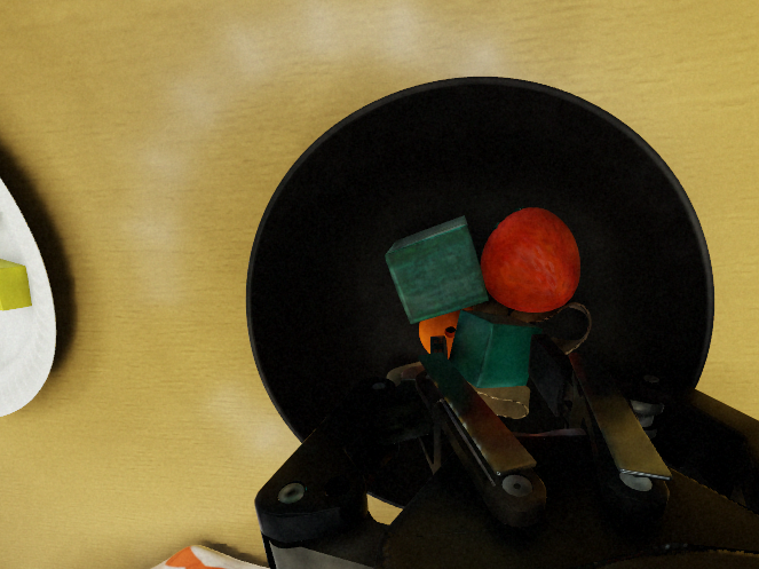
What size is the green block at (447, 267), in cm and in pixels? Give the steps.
Physical span ≈ 3.9 cm
Opposite edges: (395, 285), (477, 257)
Apparent span = √((477 - 395)² + (285 - 257)²) = 87 px
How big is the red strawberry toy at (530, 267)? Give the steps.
Physical span ≈ 4.4 cm
Opposite edges: (530, 207), (530, 312)
Apparent span = 312 - 207 = 105 px
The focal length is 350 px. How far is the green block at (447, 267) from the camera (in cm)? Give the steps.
Distance = focal length · physical span / apparent span = 350 · 3.9 / 87 = 15.7 cm
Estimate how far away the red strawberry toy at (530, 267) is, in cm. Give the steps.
Distance = focal length · physical span / apparent span = 350 · 4.4 / 105 = 14.7 cm
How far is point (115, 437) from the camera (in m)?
0.264
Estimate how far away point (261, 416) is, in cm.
23.8
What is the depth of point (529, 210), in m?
0.145
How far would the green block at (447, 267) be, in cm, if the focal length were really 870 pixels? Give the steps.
Distance = focal length · physical span / apparent span = 870 · 3.9 / 87 = 39.0 cm
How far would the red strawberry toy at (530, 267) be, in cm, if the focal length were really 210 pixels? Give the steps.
Distance = focal length · physical span / apparent span = 210 · 4.4 / 105 = 8.8 cm
